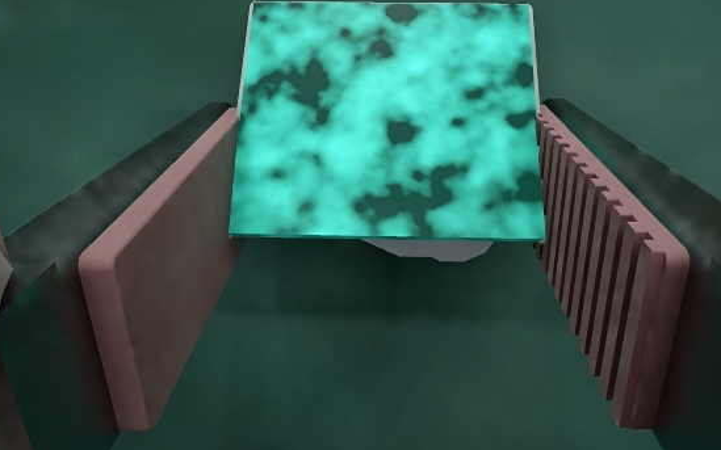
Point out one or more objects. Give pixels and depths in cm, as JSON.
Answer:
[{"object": "green circuit board", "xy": [452, 131], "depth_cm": 9.5}]

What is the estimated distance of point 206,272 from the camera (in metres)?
0.080

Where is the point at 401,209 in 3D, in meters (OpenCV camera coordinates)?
(0.006, -0.002, 0.091)

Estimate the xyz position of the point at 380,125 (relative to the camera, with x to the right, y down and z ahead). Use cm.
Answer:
(0.3, -1.5, 9.7)

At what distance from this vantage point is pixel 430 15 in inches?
4.10

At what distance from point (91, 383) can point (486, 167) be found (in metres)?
0.061

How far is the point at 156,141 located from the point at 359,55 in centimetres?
3.6

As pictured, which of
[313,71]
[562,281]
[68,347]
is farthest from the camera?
[313,71]

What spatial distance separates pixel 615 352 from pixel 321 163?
0.051 metres

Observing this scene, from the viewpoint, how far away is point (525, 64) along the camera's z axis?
0.100 meters

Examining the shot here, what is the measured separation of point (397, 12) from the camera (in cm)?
10.5

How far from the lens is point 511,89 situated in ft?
0.321

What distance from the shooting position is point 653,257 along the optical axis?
52 mm

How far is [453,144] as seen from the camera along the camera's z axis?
95 millimetres

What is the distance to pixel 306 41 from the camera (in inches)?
4.06

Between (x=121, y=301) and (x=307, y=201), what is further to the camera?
(x=307, y=201)

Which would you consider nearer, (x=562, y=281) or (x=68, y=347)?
(x=68, y=347)
